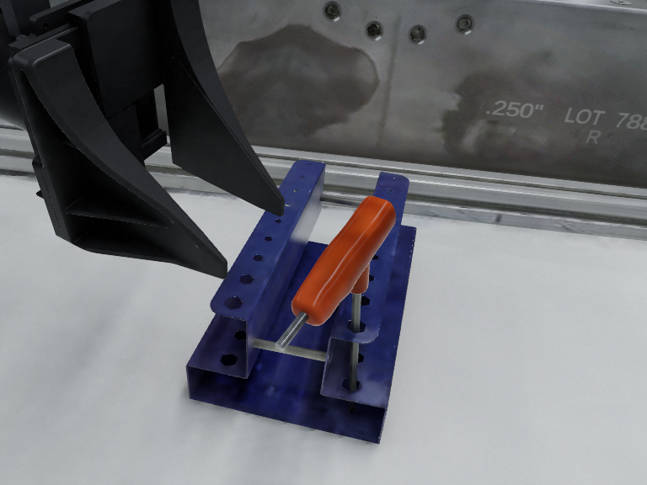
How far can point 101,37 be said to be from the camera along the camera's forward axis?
245 mm

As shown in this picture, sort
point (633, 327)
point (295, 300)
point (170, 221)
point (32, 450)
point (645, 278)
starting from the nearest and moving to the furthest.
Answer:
point (295, 300) → point (170, 221) → point (32, 450) → point (633, 327) → point (645, 278)

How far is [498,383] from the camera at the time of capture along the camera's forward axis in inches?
15.01

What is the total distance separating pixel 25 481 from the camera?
0.301 m

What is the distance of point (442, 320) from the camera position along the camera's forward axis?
42.9 centimetres

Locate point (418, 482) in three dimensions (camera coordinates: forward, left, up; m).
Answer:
(0.317, -0.054, -0.137)

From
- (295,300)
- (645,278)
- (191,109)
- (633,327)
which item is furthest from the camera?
(645,278)

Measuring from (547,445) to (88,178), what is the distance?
0.996 feet

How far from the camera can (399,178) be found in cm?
43.6

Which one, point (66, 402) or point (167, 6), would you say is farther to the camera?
point (66, 402)

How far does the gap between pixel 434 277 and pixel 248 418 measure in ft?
0.672

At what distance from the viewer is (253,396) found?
0.355 m

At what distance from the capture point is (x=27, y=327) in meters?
0.391

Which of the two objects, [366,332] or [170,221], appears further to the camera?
[366,332]

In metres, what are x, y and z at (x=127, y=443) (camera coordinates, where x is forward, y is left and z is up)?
(0.324, 0.114, -0.117)

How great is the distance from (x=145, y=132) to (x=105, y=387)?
0.536 ft

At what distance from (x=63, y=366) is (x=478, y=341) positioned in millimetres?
290

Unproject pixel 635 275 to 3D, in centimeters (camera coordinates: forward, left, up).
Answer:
(49.4, -27.6, -2.9)

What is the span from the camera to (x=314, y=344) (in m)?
0.395

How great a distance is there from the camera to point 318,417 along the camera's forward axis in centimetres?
34.5

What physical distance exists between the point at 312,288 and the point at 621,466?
244mm

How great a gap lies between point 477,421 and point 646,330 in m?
0.181
